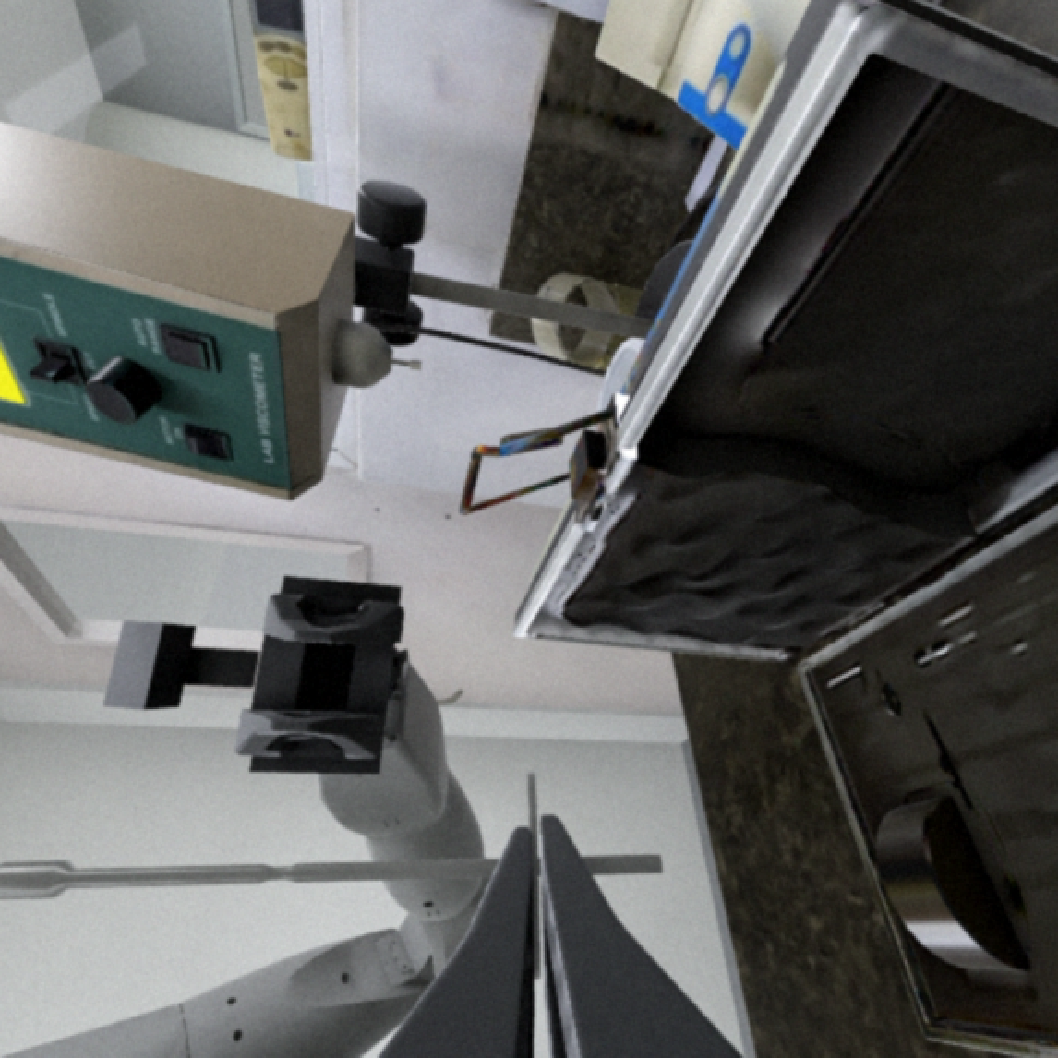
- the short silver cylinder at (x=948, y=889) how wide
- ~3.0 cm.
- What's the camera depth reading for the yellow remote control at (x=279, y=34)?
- ~45.7 cm.
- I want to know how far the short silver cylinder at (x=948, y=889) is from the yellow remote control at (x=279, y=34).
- ~68.7 cm.
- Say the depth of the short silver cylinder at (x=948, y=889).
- ~16.5 cm.
